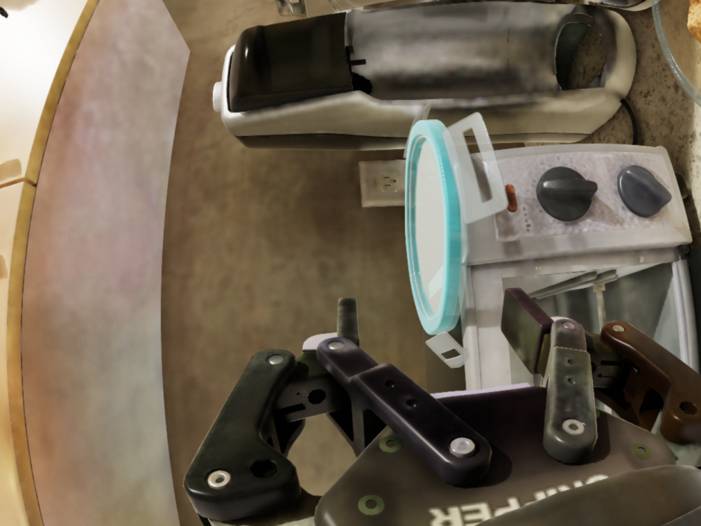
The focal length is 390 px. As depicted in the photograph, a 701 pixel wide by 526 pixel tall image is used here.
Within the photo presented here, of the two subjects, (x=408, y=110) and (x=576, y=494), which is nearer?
(x=576, y=494)

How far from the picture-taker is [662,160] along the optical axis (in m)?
0.221

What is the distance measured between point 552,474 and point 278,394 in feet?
0.238

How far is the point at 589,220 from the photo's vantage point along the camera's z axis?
0.222 metres

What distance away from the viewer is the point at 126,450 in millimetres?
391

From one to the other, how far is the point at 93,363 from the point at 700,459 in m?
0.489

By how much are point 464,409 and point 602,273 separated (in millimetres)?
235

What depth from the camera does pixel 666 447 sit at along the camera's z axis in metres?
0.063

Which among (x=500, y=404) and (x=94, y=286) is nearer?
(x=500, y=404)

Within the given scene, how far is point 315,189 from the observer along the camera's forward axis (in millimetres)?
569

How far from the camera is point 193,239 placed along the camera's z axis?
0.561m

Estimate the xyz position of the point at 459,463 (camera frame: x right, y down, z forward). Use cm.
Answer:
(2.1, 3.8, 6.5)

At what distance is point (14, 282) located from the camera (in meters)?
0.255

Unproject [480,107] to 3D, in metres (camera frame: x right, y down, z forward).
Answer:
(0.120, -0.144, 0.328)

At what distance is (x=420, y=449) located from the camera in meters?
0.074

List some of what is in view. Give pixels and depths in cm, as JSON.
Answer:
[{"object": "plastic container lid", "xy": [437, 161], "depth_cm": 22.9}, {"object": "drink machine", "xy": [515, 53], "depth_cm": 37.3}]

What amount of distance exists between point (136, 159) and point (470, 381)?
1.651ft

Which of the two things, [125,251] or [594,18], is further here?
[125,251]
